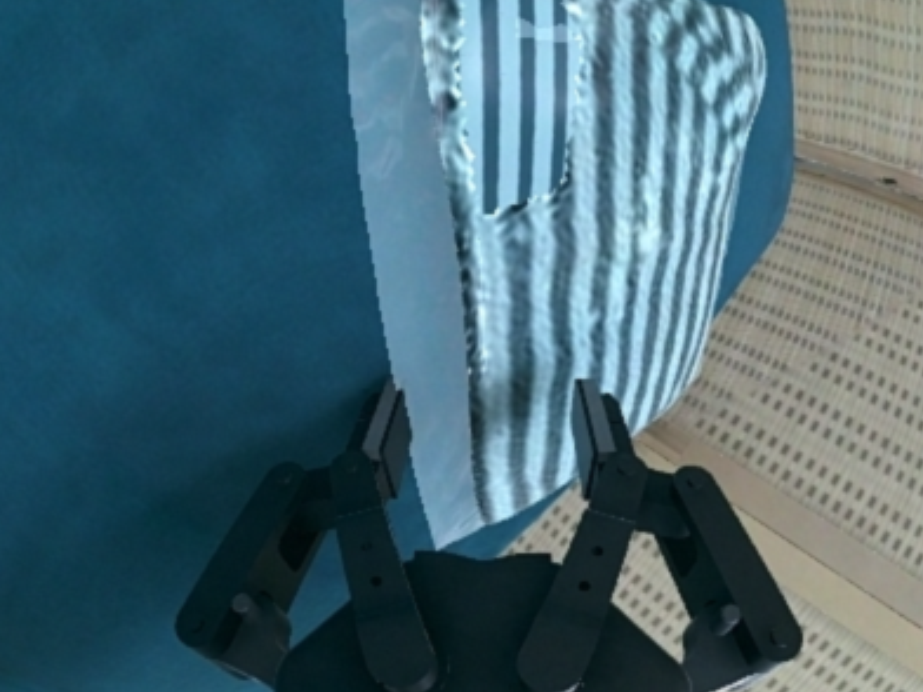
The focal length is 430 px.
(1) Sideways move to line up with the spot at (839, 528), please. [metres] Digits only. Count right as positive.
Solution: +0.323
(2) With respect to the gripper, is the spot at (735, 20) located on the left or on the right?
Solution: right
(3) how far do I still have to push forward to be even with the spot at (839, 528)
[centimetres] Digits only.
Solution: 4.7
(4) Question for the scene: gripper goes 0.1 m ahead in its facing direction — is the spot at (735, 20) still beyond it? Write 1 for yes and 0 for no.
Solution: 0
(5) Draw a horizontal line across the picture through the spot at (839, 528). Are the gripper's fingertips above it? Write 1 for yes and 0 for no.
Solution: 1
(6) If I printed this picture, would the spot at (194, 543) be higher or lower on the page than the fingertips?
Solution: lower
